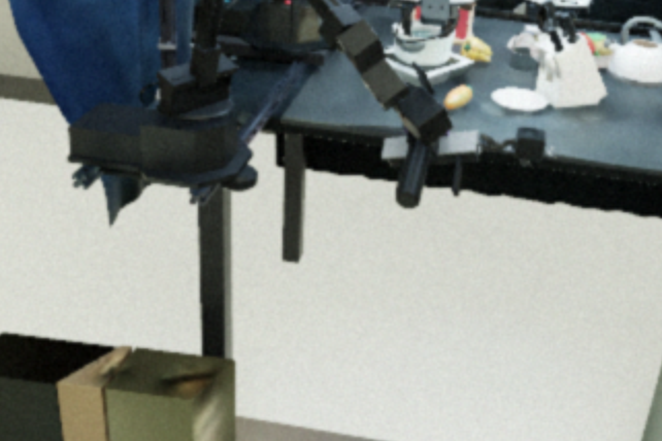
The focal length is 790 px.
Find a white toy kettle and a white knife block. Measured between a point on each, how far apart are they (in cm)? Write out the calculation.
White toy kettle: pixel (656, 66), depth ≈ 153.5 cm
White knife block: pixel (580, 60), depth ≈ 137.6 cm
Gap in the image plane ≈ 18.6 cm
Depth gap = 153.5 - 137.6 = 15.9 cm
Straight-line distance = sqrt(gap in the image plane^2 + depth gap^2) = sqrt(18.6^2 + 15.9^2) = 24.5 cm
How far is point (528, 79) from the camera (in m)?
1.540
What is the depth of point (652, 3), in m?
1.865
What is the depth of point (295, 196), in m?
2.144
